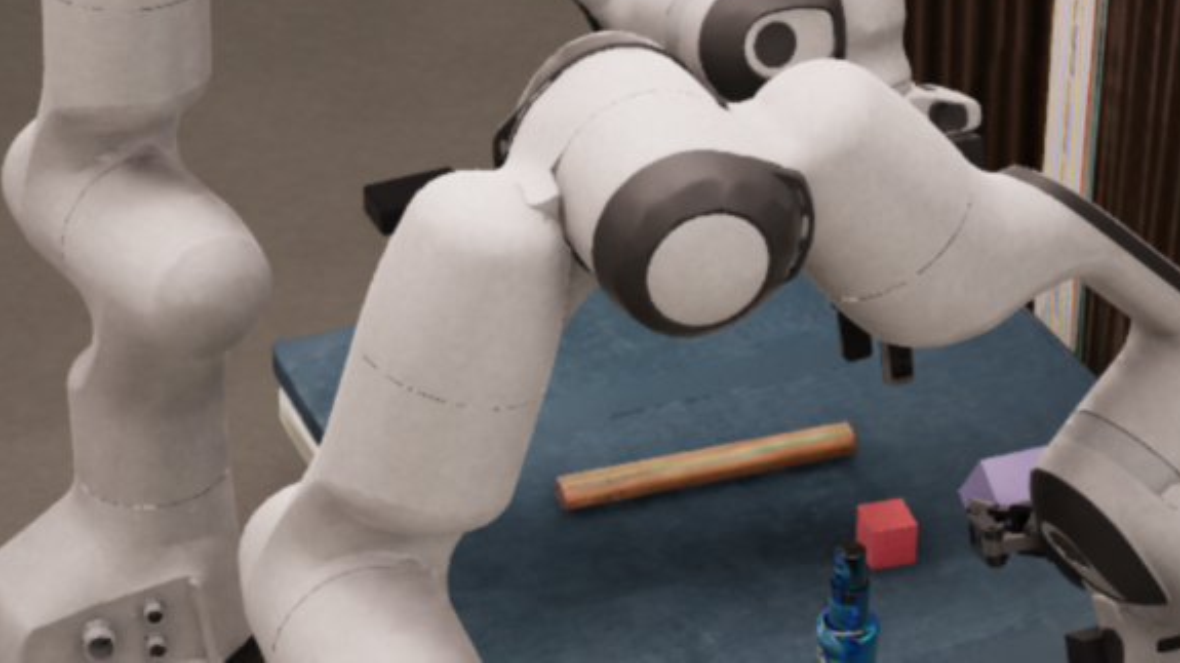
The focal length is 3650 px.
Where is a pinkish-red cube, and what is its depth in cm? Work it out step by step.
Location: (889, 522)
Opposite edges: (882, 500), (891, 566)
Size in the image = sqrt((891 - 882)^2 + (566 - 500)^2) = 67 px
Physical size ≈ 4.9 cm
Distance from the camera = focal length * physical size / size in the image = 3650 * 4.9 / 67 = 266.9 cm
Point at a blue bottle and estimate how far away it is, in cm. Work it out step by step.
Location: (850, 639)
Opposite edges: (816, 618), (880, 621)
Size in the image = sqrt((880 - 816)^2 + (621 - 618)^2) = 64 px
Physical size ≈ 4.1 cm
Distance from the camera = focal length * physical size / size in the image = 3650 * 4.1 / 64 = 233.8 cm
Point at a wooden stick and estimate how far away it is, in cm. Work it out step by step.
Location: (756, 456)
Opposite edges: (556, 494), (855, 437)
Size in the image = sqrt((855 - 556)^2 + (494 - 437)^2) = 304 px
Physical size ≈ 24.2 cm
Distance from the camera = focal length * physical size / size in the image = 3650 * 24.2 / 304 = 290.6 cm
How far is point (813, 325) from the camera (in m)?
3.005
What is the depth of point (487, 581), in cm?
271.2
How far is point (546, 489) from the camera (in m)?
2.812
